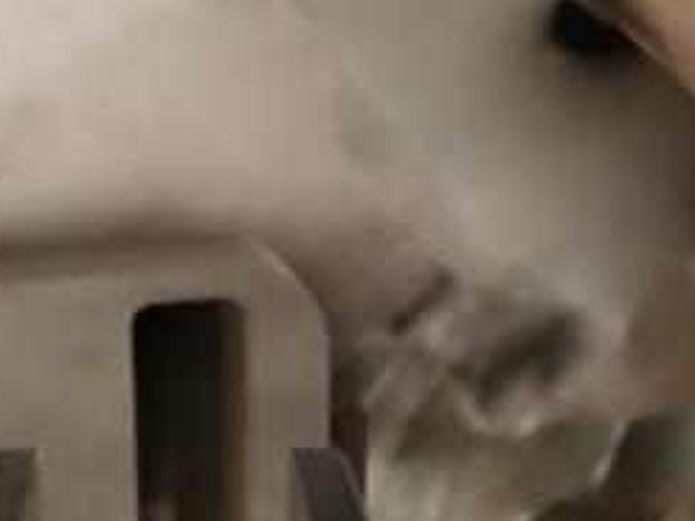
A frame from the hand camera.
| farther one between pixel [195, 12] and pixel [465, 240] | Pixel [465, 240]. |
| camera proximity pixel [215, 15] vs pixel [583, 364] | Pixel [215, 15]. |
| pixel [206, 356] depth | 20.3 cm. |
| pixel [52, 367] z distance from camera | 17.8 cm. |
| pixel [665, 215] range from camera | 23.7 cm. |
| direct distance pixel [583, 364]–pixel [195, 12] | 11.0 cm. |
